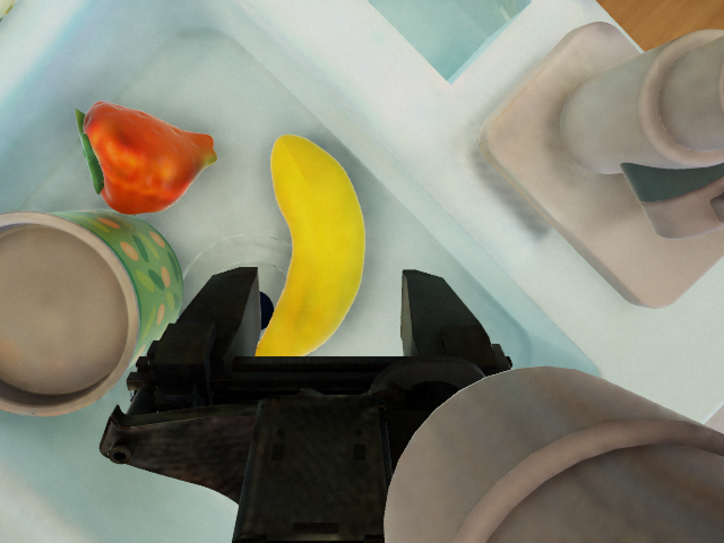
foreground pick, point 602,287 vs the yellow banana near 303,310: Point 602,287
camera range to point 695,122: 10.5 centimeters
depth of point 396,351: 23.1 centimeters
